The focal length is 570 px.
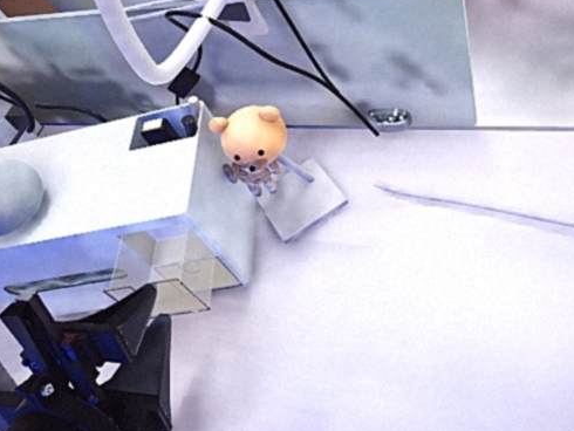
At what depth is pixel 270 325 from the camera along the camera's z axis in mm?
468

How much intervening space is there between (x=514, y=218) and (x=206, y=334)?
269 millimetres

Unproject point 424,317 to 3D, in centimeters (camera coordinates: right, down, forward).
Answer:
(10.4, 7.7, 42.6)

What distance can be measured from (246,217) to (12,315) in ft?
0.790

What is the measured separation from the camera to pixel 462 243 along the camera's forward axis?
0.448m

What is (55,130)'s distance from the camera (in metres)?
0.721

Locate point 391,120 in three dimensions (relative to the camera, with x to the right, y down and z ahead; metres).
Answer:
(0.097, -0.088, 0.514)

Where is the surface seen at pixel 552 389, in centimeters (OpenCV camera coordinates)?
(17.4, 11.4, 37.1)

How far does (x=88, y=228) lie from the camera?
16.77 inches

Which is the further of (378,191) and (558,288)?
(378,191)

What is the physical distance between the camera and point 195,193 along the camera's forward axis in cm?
42.0

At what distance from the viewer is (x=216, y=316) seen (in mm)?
490

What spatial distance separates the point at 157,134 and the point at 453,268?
0.265 meters

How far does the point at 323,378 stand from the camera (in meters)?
0.428

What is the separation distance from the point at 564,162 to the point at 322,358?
254 mm

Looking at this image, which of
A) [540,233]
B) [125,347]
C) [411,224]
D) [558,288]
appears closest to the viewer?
[125,347]

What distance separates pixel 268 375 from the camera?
445 millimetres

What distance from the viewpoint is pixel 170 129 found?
18.91 inches

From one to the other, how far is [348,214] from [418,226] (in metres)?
0.064

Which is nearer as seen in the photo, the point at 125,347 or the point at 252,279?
the point at 125,347

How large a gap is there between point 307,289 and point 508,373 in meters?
0.166

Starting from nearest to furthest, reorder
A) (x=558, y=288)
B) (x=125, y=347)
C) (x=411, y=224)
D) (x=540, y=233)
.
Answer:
(x=125, y=347) → (x=558, y=288) → (x=540, y=233) → (x=411, y=224)

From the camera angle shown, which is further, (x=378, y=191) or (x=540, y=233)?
(x=378, y=191)
